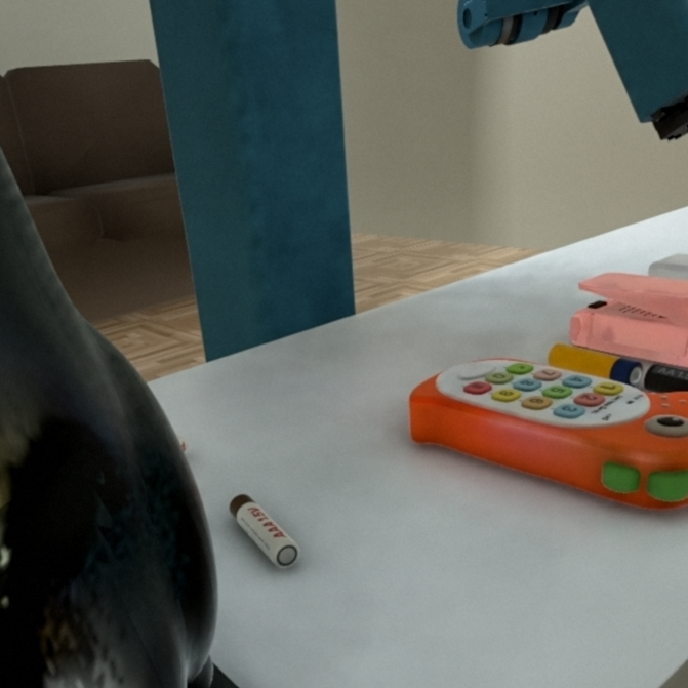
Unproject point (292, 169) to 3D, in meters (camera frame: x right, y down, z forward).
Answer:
(-0.054, -0.171, 0.795)

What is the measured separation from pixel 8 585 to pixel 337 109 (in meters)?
0.778

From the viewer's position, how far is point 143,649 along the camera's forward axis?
11.2cm

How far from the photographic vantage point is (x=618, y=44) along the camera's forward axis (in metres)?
0.470

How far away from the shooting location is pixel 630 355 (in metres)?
0.429

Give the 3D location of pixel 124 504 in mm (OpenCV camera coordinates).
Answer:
(-36, 26, 118)

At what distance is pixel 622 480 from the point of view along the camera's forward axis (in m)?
0.268

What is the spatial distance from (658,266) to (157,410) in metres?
0.480

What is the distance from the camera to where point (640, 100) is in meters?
0.467

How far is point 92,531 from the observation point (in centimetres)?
11.0

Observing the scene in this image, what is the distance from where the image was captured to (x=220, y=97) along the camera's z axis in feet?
2.474

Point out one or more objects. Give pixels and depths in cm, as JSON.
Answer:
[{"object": "orange dinosaur toy phone", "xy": [585, 429], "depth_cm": 28.9}, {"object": "small white battery", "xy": [260, 533], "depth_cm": 25.7}]

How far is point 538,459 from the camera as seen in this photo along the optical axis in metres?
0.297
